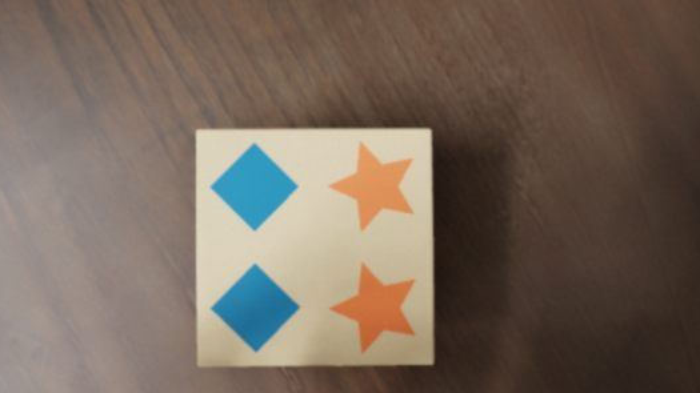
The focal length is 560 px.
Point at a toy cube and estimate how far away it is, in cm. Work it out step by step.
Pixel: (355, 264)
Opposite edges: (315, 127), (315, 366)
Apparent size = 366 - 127 = 239 px
Real size ≈ 4.9 cm
Depth = focal length · real size / apparent size = 560 · 4.9 / 239 = 11.5 cm
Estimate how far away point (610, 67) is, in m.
0.166
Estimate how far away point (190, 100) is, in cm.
16.5
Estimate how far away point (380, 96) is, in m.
0.165
